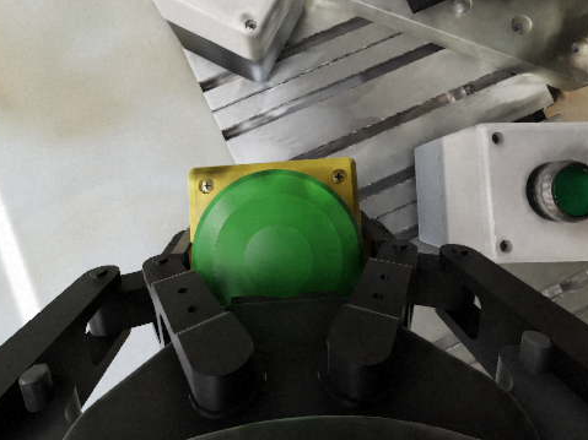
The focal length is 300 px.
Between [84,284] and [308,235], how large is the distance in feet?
0.236

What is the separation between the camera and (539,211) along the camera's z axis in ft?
0.499

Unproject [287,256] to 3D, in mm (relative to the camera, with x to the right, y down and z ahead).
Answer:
(-3, 11, 100)

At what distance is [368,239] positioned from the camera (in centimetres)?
12.3

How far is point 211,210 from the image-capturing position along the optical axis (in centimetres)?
10.2

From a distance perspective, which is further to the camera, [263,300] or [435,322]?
[435,322]

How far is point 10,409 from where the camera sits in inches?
2.51

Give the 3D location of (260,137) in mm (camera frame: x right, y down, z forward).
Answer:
(-26, -62, 215)

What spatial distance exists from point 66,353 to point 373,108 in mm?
216

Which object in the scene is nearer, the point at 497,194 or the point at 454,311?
the point at 454,311

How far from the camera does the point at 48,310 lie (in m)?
0.084

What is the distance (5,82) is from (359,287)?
281 millimetres

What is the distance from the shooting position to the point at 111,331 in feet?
0.338

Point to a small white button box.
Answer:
(481,208)

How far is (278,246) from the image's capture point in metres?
0.100

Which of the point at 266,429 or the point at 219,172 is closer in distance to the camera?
the point at 266,429

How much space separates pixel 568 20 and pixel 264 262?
0.280m

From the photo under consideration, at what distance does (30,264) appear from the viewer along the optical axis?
210 millimetres
